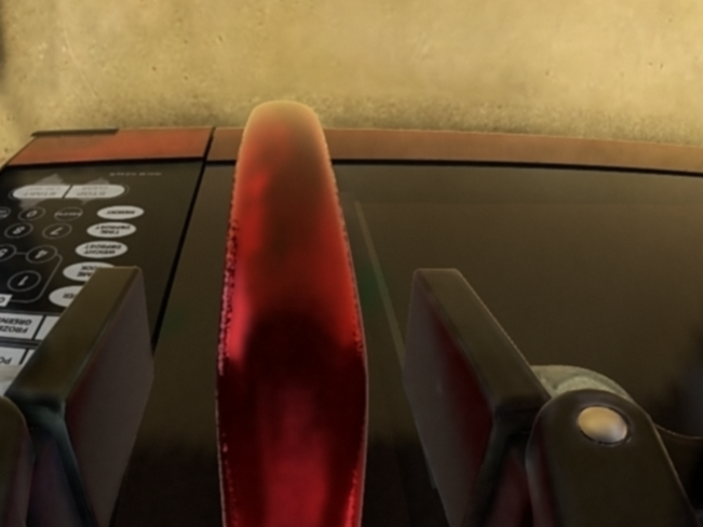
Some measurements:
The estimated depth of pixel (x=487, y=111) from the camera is 308 mm.
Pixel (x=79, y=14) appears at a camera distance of 242 mm.
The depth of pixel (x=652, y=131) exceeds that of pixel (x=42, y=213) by 156 mm.
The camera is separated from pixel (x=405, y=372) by 88 mm.
